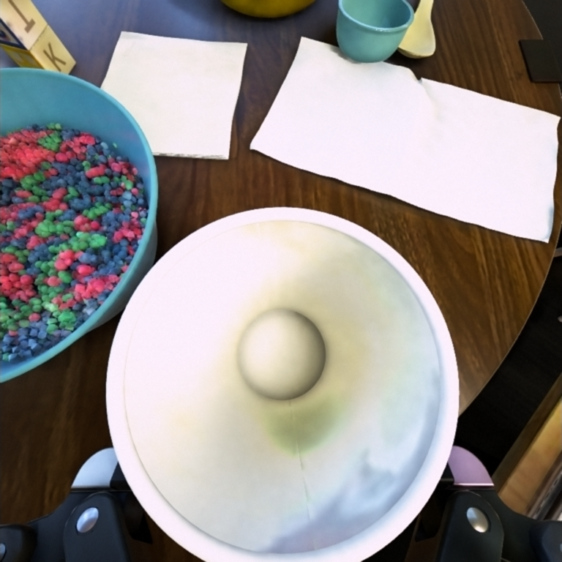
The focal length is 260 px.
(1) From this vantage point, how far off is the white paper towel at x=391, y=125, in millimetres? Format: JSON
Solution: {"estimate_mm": 209}
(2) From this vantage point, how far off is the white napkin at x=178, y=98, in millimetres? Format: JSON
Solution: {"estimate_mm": 225}
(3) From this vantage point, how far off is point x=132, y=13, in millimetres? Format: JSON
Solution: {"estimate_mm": 254}
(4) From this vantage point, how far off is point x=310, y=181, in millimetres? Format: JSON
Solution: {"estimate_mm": 210}
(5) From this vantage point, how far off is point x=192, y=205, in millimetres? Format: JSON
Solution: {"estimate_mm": 204}
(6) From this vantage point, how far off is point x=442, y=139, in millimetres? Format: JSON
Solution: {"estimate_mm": 214}
